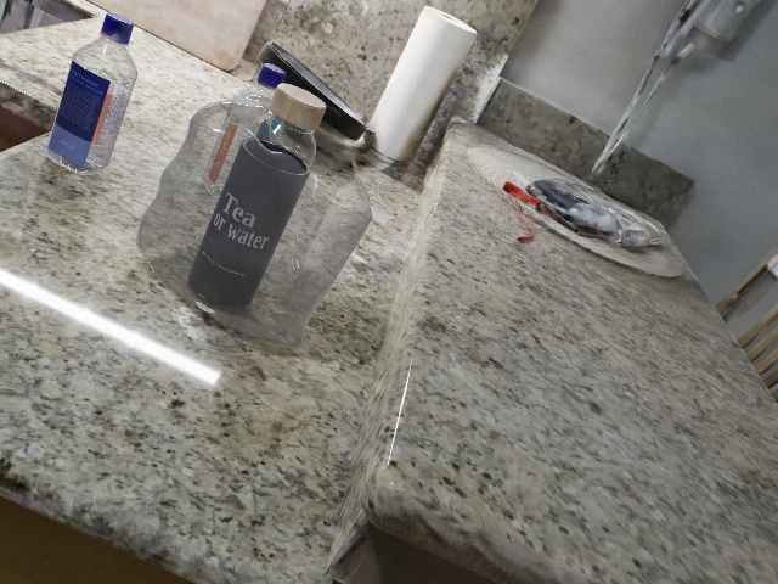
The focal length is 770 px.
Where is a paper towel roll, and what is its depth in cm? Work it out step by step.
Position in the image: (417, 111)
Edges: (383, 154), (452, 17)
Span in pixels = √((452 - 383)² + (154 - 17)²) = 153 px
Actual span ≈ 27.5 cm
Distance = focal length × actual span / span in pixels = 770 × 27.5 / 153 = 138.4 cm
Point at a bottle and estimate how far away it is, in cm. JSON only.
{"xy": [277, 129], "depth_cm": 71.5}
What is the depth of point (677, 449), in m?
0.721
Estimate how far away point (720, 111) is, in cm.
154.0
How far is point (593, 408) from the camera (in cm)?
71.4
